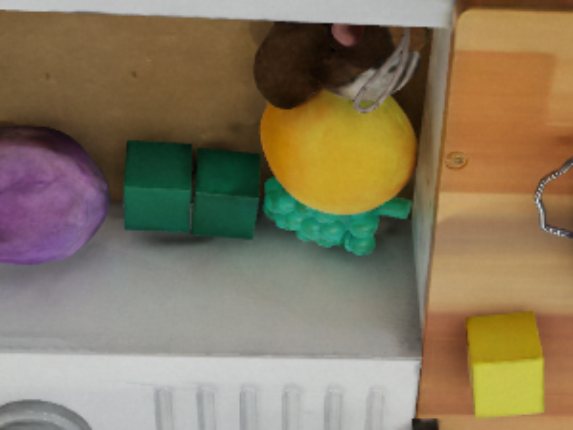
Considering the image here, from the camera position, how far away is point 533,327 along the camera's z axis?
48.7 centimetres

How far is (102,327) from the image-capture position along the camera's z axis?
530mm

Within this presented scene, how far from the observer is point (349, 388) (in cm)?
52.5

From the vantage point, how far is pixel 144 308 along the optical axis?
540mm

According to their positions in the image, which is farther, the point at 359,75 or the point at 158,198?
the point at 158,198

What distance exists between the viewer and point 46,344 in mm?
521

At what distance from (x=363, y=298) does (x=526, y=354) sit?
9.4 centimetres

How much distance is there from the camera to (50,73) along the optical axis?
542 mm

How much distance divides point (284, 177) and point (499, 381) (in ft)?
0.401

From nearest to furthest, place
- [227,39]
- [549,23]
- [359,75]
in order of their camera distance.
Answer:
[549,23]
[359,75]
[227,39]

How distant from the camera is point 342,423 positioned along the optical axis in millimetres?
538

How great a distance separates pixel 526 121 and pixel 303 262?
0.156 meters

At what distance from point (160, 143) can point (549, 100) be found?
0.202 metres

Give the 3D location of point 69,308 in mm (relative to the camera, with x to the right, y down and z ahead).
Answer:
(-93, 40, 540)

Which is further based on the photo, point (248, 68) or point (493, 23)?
point (248, 68)

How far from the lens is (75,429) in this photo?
20.98 inches

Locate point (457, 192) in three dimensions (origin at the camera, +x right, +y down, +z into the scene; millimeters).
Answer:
(65, -8, 462)
